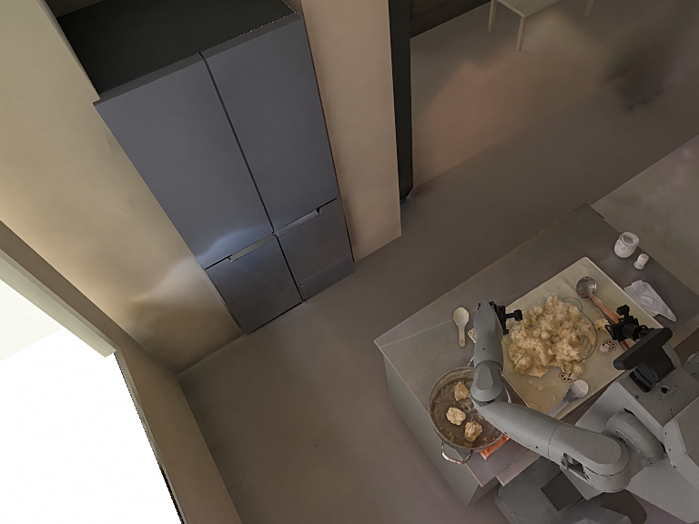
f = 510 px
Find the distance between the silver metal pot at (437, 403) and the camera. 2.05 m.
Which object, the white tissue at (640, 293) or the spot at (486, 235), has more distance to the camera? The spot at (486, 235).
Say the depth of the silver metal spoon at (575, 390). 2.00 m.
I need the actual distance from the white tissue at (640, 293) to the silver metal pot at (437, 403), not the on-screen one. 1.04 m.
